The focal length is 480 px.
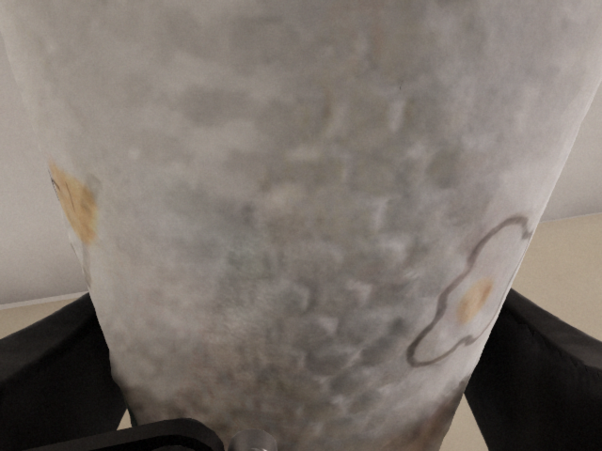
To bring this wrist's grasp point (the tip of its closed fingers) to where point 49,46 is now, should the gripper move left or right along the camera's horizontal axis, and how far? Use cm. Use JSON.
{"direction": "left", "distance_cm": 2.2}

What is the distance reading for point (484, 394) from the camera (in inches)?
4.11

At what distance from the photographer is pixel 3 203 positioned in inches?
10.81

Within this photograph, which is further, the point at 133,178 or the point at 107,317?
the point at 107,317

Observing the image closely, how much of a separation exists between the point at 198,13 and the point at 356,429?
0.196ft

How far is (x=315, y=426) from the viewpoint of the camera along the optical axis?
0.223ft

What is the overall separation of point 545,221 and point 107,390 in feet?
1.26

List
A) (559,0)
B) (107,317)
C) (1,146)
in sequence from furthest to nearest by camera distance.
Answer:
(1,146)
(107,317)
(559,0)

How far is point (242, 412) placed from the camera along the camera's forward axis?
0.07m

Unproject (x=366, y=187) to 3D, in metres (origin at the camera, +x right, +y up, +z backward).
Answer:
(0.006, 0.003, -0.044)

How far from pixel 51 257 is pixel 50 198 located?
0.148ft

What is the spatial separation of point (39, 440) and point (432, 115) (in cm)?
7.4

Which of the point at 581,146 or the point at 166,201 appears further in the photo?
the point at 581,146

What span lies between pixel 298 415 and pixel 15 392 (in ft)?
0.13

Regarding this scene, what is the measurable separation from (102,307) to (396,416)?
4.6 cm

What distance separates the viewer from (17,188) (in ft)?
0.89

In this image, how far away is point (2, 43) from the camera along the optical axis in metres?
0.23

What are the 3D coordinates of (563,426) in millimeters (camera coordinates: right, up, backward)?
(42, -32, -76)

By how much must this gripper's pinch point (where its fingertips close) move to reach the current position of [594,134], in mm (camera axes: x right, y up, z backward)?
(217, 87, -226)

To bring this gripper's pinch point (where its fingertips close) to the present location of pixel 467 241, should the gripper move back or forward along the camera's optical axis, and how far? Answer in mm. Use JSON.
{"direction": "back", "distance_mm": 74}

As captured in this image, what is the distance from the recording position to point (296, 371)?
60 mm

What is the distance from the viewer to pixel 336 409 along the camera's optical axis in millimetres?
66

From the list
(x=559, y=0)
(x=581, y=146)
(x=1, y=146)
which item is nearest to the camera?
(x=559, y=0)

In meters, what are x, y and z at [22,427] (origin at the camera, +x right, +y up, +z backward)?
(-0.039, -0.029, -0.068)

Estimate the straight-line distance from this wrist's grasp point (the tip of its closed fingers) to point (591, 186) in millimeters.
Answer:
352

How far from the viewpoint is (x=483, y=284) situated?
61 millimetres

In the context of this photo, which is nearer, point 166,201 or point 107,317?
point 166,201
